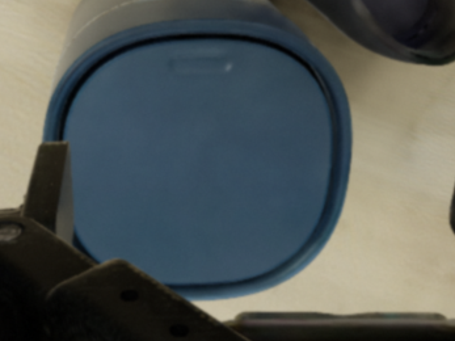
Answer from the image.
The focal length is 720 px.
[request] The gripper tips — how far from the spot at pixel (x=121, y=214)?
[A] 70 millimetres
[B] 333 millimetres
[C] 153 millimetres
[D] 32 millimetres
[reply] [C]
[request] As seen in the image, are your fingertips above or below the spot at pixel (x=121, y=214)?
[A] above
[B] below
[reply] [A]
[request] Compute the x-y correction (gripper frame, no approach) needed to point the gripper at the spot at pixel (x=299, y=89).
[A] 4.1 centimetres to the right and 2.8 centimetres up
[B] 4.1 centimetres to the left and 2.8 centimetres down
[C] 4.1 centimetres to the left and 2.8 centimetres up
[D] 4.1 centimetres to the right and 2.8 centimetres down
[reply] [D]
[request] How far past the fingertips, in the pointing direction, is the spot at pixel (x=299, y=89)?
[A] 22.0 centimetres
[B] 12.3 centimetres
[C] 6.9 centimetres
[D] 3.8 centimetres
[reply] [B]
